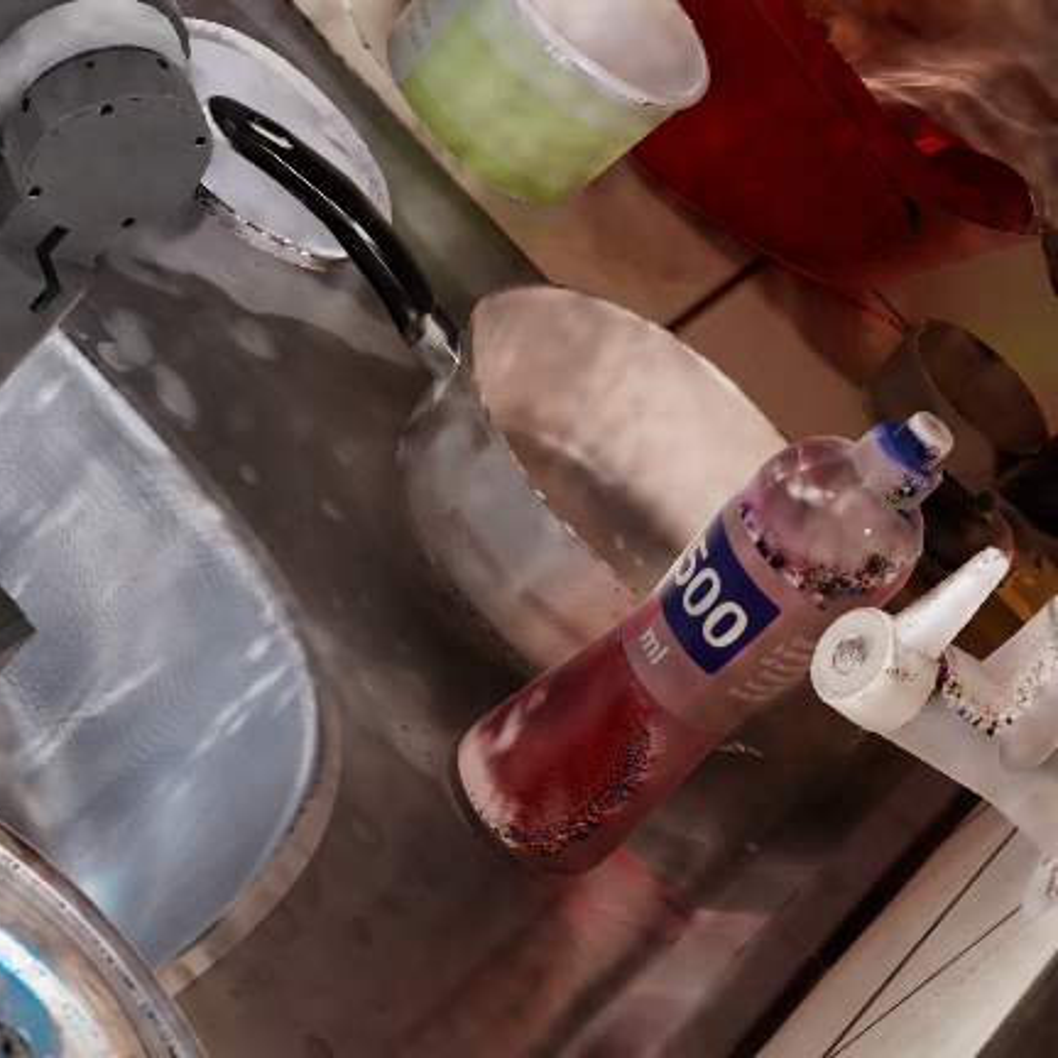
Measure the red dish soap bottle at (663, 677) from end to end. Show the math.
Real size ≈ 21.5 cm
Edge pixels: (493, 834), (942, 423)
Size in pixels = sqrt((942 - 493)^2 + (834 - 423)^2) = 609 px
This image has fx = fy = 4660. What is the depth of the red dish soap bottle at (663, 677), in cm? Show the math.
Depth = focal length * real size / size in pixels = 4660 * 21.5 / 609 = 164.5 cm
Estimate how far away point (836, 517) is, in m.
1.522
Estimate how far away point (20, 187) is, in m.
1.317
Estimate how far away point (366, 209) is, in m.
1.673
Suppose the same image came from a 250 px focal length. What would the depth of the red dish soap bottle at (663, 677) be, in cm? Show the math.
Depth = focal length * real size / size in pixels = 250 * 21.5 / 609 = 8.8 cm
